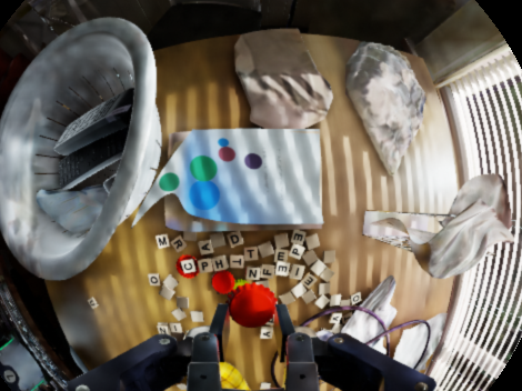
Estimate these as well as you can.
<question>How would the gripper need to translate, in its own coordinates, for its tips to touch the paperback book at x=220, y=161?</question>
<answer>left by 3.7 centimeters, up by 12.6 centimeters, forward by 12.2 centimeters</answer>
<question>How would the gripper need to translate, in its own coordinates, for its tips to touch the brown paper bag at x=302, y=91?</question>
<answer>right by 7.4 centimeters, up by 23.5 centimeters, forward by 13.8 centimeters</answer>
<question>How would the gripper need to translate, in its own coordinates, for its tips to touch the white colander bowl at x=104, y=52?</question>
<answer>left by 16.1 centimeters, up by 24.3 centimeters, forward by 2.3 centimeters</answer>
